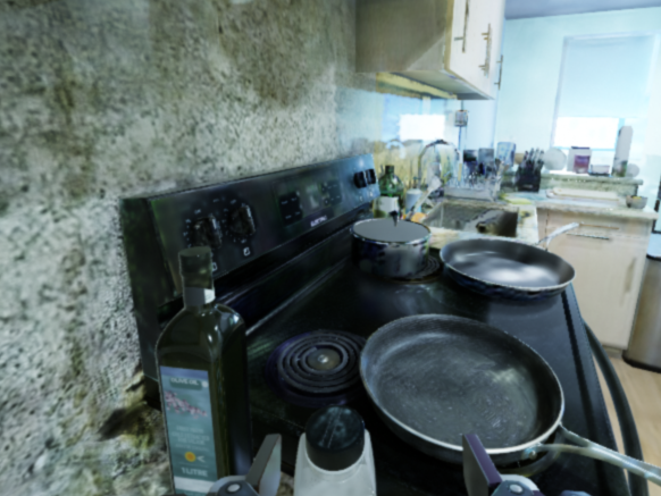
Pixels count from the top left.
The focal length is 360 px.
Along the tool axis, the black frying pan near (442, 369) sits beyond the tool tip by 15.6 inches.
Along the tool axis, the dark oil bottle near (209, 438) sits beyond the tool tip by 8.5 inches.
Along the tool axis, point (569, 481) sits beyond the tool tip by 9.7 inches.
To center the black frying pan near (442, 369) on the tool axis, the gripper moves 4.8 inches right and 3.7 inches down.
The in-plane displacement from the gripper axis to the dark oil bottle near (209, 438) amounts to 6.6 inches left and 4.1 inches down.
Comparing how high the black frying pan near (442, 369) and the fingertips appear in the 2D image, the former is higher.
